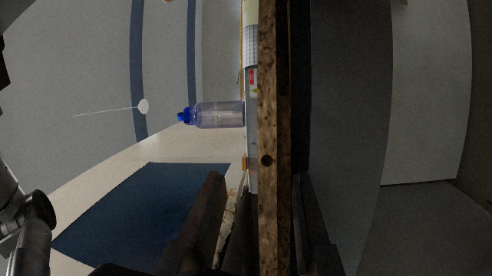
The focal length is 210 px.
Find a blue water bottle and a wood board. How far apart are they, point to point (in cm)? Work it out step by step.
Blue water bottle: pixel (232, 109), depth: about 70.9 cm
Wood board: pixel (271, 264), depth: about 9.0 cm
Gap across the image: about 23.3 cm
Depth gap = 70.9 - 9.0 = 61.9 cm
Distance = sqrt(gap across the image^2 + depth gap^2) = sqrt(23.3^2 + 61.9^2) = 66.1 cm
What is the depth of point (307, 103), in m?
0.122
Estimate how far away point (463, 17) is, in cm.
58.5
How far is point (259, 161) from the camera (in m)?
0.090
